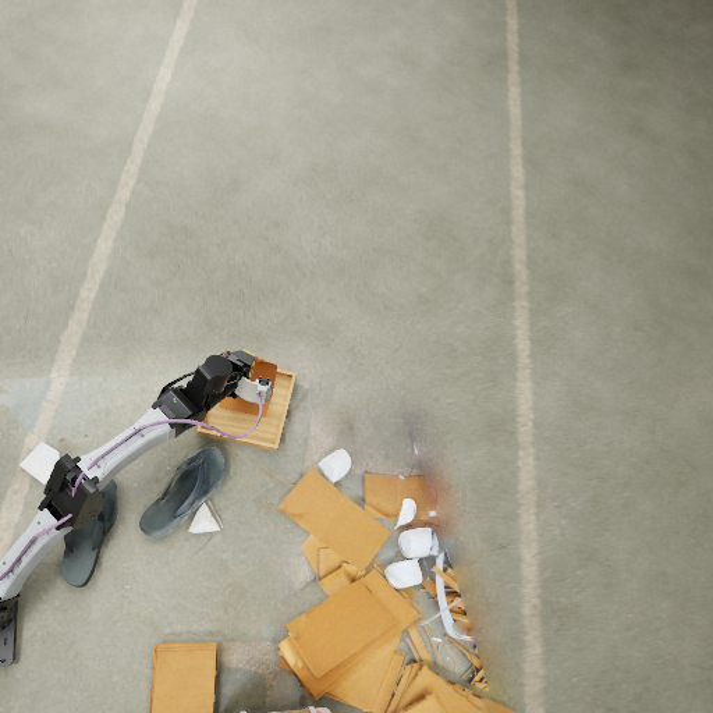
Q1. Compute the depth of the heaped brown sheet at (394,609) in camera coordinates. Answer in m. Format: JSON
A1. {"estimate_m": 1.46}

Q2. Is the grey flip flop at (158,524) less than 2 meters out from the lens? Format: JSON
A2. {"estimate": true}

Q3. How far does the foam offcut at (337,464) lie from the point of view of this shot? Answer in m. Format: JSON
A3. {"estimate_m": 1.58}

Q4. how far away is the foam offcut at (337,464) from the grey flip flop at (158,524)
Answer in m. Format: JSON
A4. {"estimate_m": 0.43}

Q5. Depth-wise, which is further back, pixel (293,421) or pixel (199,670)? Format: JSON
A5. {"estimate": "pixel (293,421)"}

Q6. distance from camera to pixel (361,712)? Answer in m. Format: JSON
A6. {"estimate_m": 1.36}

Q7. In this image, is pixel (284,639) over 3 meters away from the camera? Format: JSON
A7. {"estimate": false}

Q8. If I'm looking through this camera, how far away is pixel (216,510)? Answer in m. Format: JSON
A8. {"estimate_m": 1.51}

